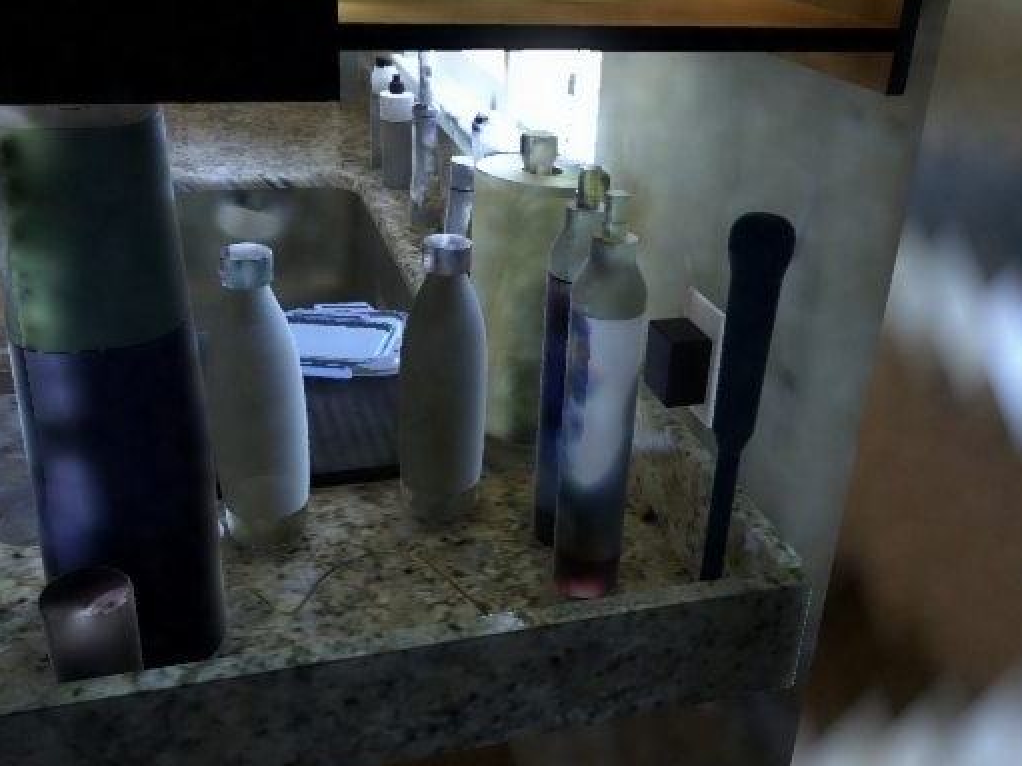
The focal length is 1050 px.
<question>What gripper opening do I need for the bottle @ [431, 487]?</question>
<answer>8.2 cm.</answer>
<question>What is the maximum extent of the bottle @ [431, 487]?</question>
<answer>28.1 cm.</answer>
<question>What's the straight distance from the dark hand blender @ [749, 329] over to the bottle @ [431, 487]?</question>
<answer>38.5 cm.</answer>
<question>Say which is more distant from the camera: the dark hand blender or the bottle @ [431, 487].</question>
<answer>The bottle.</answer>
